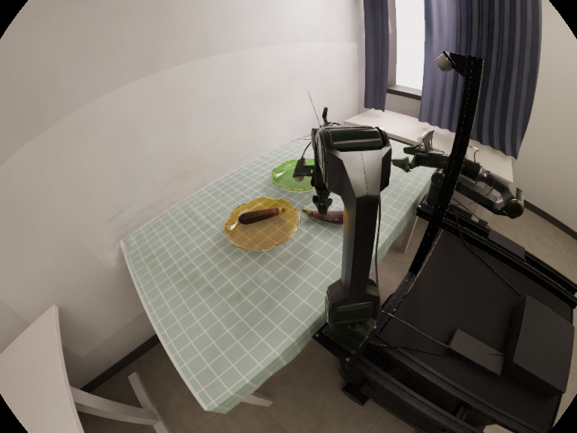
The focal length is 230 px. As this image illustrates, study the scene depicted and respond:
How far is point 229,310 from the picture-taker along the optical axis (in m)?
0.561

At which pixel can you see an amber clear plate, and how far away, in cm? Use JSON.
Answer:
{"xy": [240, 234], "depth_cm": 76.0}

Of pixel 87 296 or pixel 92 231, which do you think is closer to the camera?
pixel 92 231

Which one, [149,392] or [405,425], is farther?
[149,392]

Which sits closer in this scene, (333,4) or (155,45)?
(155,45)

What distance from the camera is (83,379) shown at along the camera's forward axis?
79.7 cm

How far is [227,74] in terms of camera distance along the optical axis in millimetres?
854

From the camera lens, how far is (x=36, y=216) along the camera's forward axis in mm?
496

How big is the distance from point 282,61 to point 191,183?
2.492 feet

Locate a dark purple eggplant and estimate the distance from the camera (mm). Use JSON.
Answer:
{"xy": [266, 214], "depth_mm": 780}

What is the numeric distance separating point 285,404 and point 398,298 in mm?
838

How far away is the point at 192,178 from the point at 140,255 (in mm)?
415

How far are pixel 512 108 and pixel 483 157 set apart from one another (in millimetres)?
407

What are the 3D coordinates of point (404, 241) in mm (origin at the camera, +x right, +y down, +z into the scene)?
(788, 171, 1445)

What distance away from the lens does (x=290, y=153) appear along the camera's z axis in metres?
1.170

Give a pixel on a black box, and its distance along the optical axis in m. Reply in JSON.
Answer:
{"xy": [530, 314], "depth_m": 0.352}

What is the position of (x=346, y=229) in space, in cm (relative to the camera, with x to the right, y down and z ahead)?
(8.1, 1.8, 31.9)

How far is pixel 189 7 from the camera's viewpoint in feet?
1.904

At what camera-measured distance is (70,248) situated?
0.647m

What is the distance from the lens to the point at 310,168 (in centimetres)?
63.9
